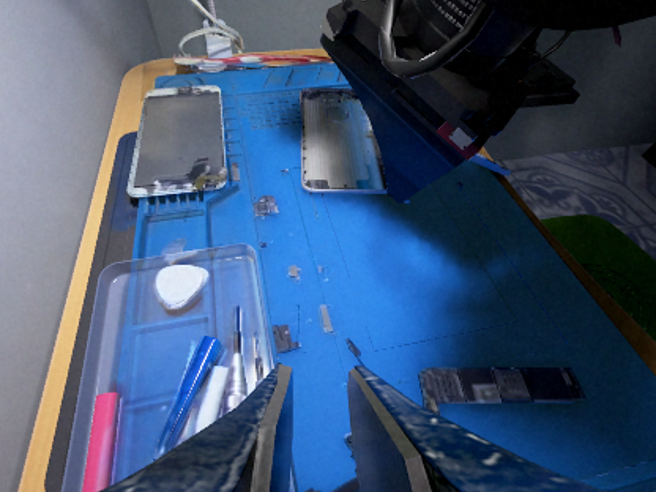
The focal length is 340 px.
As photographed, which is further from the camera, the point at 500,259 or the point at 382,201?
the point at 382,201

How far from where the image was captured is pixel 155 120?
0.297 m

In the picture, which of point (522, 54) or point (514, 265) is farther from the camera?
point (514, 265)

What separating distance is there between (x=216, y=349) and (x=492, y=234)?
215 mm

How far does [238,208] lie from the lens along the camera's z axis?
26.3 centimetres

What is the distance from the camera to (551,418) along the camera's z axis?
195mm

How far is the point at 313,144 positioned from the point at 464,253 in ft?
0.531

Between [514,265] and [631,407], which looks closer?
[631,407]

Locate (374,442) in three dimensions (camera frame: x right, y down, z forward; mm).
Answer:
(9, 37, 67)

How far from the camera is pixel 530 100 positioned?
39.9 centimetres

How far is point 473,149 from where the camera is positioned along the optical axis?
6.32 inches

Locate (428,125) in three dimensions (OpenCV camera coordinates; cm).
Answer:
(4.8, -5.9, 16.7)

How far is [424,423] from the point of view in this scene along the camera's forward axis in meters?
0.057

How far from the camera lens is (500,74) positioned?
16.8cm

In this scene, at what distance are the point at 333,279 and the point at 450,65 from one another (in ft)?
0.461

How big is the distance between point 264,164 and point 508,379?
235 mm

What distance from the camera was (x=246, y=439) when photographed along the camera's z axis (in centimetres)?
5.1
